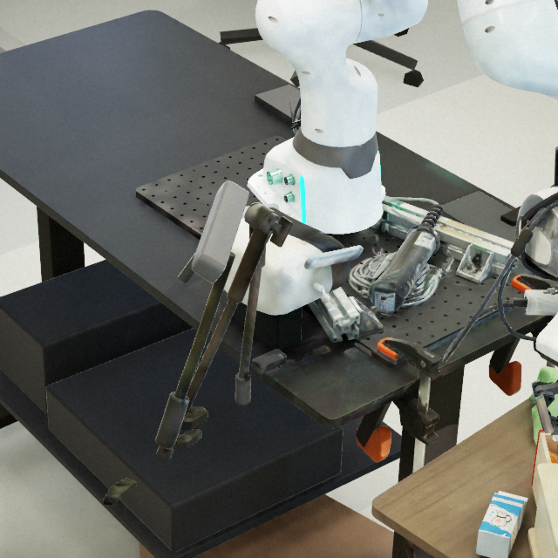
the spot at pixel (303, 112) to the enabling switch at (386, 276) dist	0.27 metres
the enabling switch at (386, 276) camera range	2.32 metres
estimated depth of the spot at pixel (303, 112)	2.37 metres
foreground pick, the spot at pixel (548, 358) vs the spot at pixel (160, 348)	the spot at pixel (548, 358)
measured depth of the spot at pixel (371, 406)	2.18 metres
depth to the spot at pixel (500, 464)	2.15 metres
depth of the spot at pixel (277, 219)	2.08 metres
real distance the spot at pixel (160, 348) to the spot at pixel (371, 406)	0.93 metres
